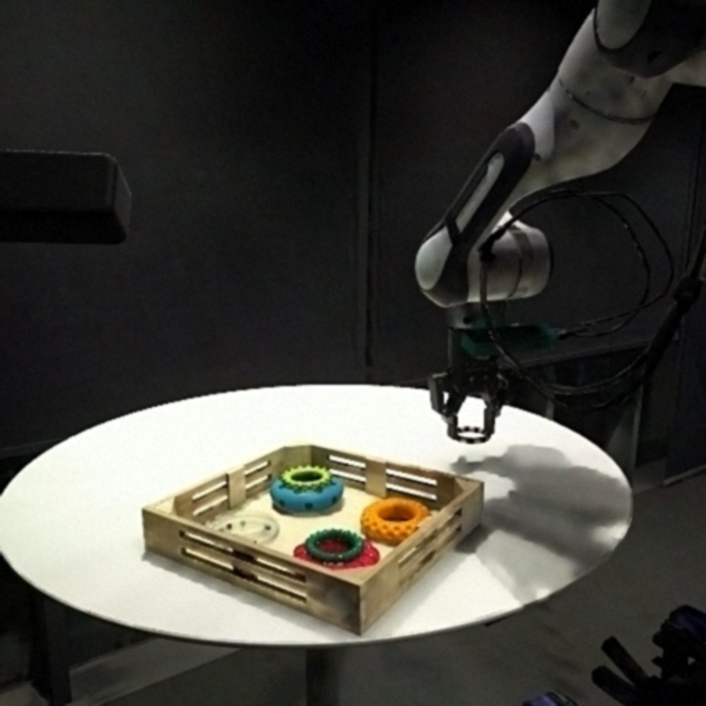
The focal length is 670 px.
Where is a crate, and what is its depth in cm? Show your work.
Pixel: (179, 528)
Edge pixels: (160, 499), (438, 562)
Span in pixels = √((438 - 160)² + (562 - 499)²) = 285 px
True span ≈ 32.8 cm
Depth = focal length × true span / span in pixels = 670 × 32.8 / 285 = 77.1 cm
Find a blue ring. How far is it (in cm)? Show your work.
Pixel: (335, 488)
Edge pixels: (271, 496), (343, 492)
Span in pixels = √((343 - 271)² + (496 - 492)²) = 72 px
True span ≈ 9.3 cm
Depth = focal length × true span / span in pixels = 670 × 9.3 / 72 = 86.5 cm
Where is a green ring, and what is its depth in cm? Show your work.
Pixel: (326, 472)
Edge pixels: (281, 479), (332, 479)
Span in pixels = 332 - 281 = 51 px
True span ≈ 6.7 cm
Depth = focal length × true span / span in pixels = 670 × 6.7 / 51 = 88.0 cm
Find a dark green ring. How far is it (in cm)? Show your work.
Pixel: (316, 539)
Edge pixels: (305, 546), (363, 546)
Span in pixels = 363 - 305 = 58 px
True span ≈ 6.2 cm
Depth = focal length × true span / span in pixels = 670 × 6.2 / 58 = 71.6 cm
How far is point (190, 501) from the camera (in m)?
0.821
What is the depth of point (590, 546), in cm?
77.9
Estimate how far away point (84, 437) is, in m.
1.169
